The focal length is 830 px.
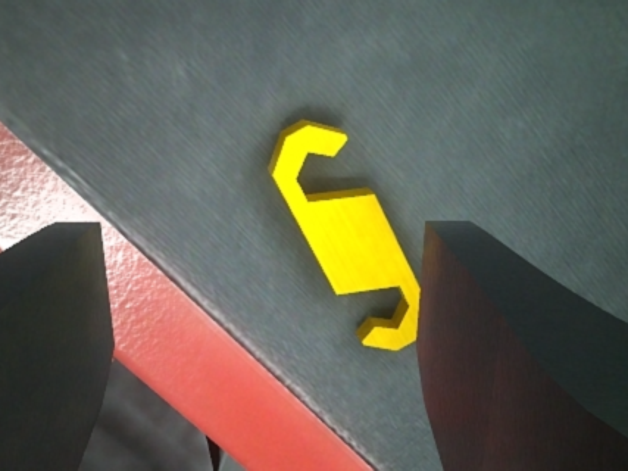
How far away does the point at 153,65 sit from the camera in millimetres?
223

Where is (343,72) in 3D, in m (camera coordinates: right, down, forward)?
(0.008, -0.047, 0.237)

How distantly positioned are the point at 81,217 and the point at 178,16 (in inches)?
2.49

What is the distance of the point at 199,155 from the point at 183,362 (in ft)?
0.223

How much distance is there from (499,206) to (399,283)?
0.137ft

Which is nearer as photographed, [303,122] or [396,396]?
[303,122]

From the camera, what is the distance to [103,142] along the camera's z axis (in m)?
0.227

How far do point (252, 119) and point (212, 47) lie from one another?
2.3 centimetres

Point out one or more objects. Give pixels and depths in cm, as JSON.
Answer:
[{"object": "link", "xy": [361, 252], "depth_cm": 24.7}]

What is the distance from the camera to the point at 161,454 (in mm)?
817

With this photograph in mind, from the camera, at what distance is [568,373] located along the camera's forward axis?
0.065 m

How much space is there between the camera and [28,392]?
0.086 metres

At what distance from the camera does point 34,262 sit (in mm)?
91

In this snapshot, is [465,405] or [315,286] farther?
[315,286]

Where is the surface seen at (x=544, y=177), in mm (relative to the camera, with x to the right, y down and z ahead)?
(74, -19, 265)

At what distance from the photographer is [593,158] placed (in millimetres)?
267

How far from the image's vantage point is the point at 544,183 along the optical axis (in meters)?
0.265

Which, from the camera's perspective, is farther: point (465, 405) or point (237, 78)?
point (237, 78)
